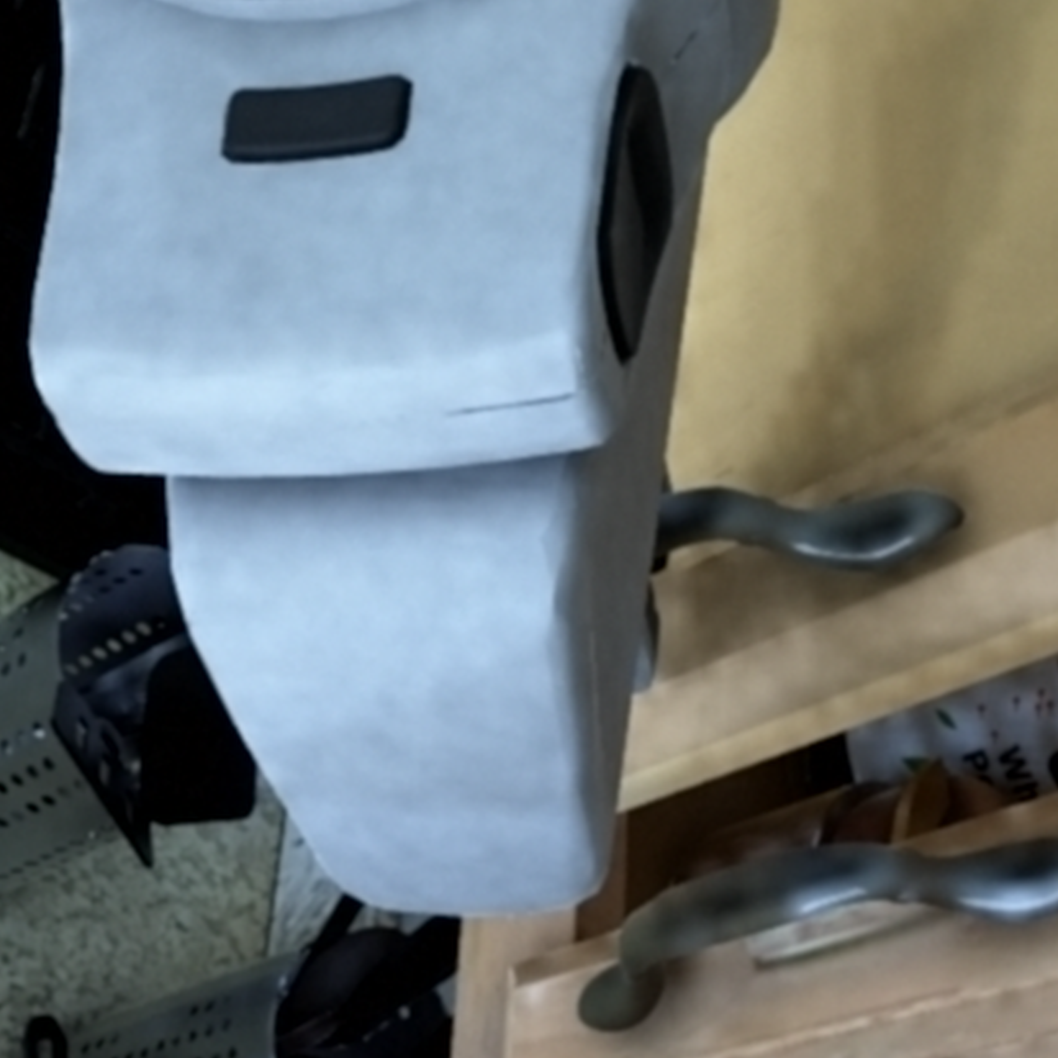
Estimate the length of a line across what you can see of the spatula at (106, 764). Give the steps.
Actual size ≈ 6.6 cm
Edges: (56, 688), (151, 831)
Apparent size = sqrt((151 - 56)^2 + (831 - 688)^2) = 172 px
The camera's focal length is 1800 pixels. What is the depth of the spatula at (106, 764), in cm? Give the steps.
Depth = focal length * actual size / apparent size = 1800 * 6.6 / 172 = 69.1 cm
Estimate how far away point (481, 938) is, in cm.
45.7
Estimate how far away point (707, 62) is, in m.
0.217
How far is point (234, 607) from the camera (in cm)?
21.1
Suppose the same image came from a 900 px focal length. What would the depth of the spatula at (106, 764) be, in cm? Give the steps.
Depth = focal length * actual size / apparent size = 900 * 6.6 / 172 = 34.5 cm
